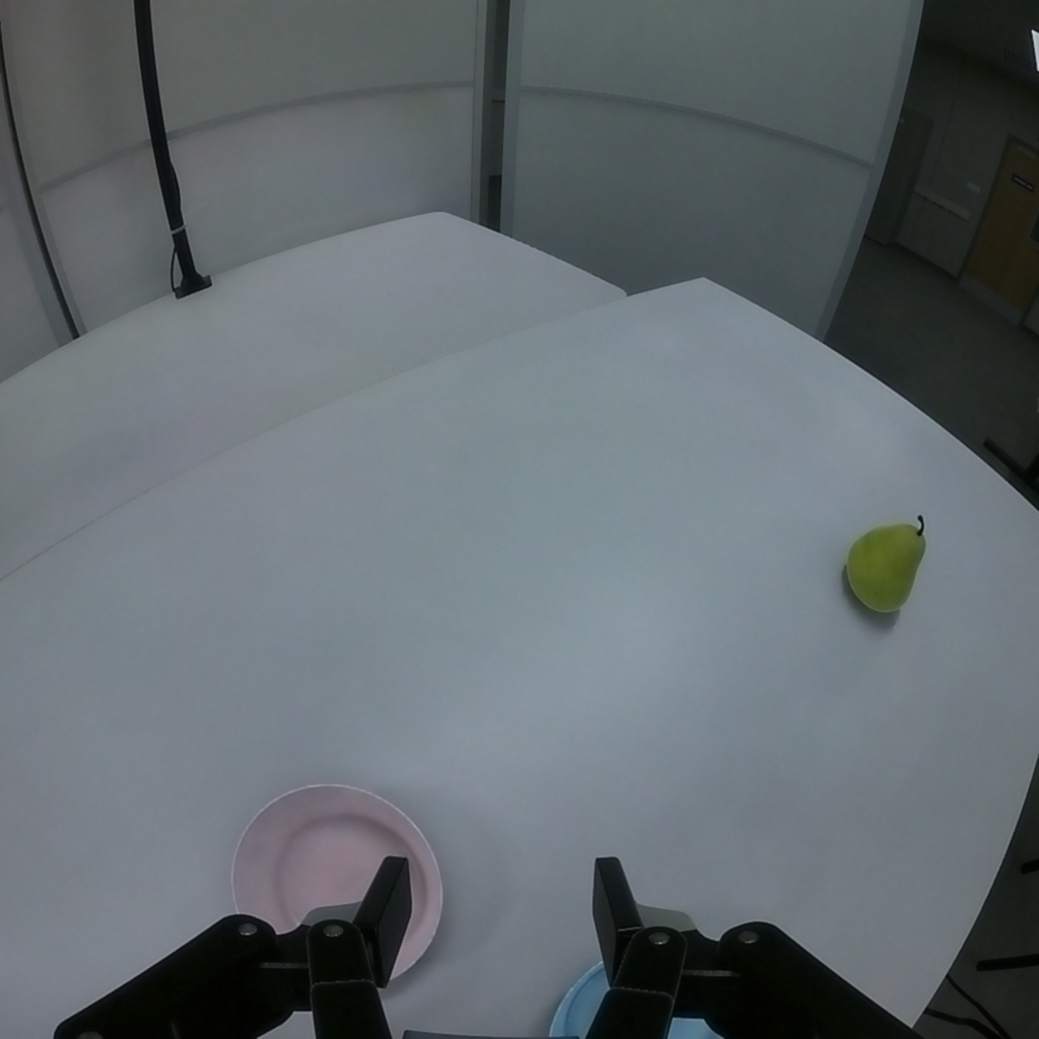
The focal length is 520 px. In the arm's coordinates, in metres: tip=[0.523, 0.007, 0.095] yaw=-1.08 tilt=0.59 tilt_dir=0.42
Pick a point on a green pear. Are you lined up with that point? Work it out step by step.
Green pear: at (872, 559)
Where the gripper would land: (496, 884)
Offset right in the image ~ 0.316 m
Offset up in the image ~ 0.218 m
Image right, in the arm's axes = (cos(yaw), sin(yaw)) = (cos(-1.08), sin(-1.08)) = (0.471, -0.882)
Image up, in the arm's axes = (-sin(yaw), cos(yaw)) = (0.882, 0.471)
Move = offset right * image right + offset up * image up = 0.316 * (0.471, -0.882) + 0.218 * (0.882, 0.471) = (0.341, -0.176) m
Target = tip + move = (0.523, 0.007) + (0.341, -0.176) = (0.864, -0.169) m
Length of the move = sqrt(0.341**2 + (-0.176)**2) = 0.384 m
Lined up (within 0.02 m)? 0.384 >= 0.02, so no
